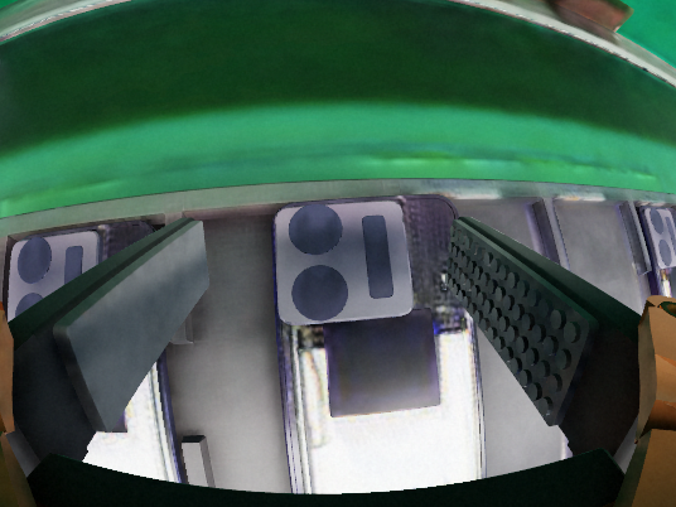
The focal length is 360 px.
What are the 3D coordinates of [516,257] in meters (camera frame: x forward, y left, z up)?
(0.067, -0.036, -0.001)

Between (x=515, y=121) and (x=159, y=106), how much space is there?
23.5 centimetres

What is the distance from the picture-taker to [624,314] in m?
0.040

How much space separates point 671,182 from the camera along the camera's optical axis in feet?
0.863

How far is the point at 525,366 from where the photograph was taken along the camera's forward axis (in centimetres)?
5.7

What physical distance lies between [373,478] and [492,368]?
74 mm

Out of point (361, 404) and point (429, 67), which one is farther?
point (429, 67)

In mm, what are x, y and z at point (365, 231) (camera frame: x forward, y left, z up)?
(134, -10, 8)

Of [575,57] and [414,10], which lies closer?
[414,10]

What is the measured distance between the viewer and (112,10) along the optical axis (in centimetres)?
19.5

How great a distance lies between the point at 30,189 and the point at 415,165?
22.5 cm

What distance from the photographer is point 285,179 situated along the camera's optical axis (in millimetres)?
178

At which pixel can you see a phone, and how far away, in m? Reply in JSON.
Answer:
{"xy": [658, 235], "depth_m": 0.185}

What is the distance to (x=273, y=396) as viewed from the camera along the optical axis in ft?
0.426

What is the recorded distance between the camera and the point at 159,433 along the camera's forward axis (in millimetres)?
110

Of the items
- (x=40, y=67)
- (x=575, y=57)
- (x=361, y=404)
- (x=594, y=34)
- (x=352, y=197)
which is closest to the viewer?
(x=361, y=404)

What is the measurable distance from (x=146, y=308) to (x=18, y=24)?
0.338 m

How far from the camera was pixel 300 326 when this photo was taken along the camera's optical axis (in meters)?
0.130
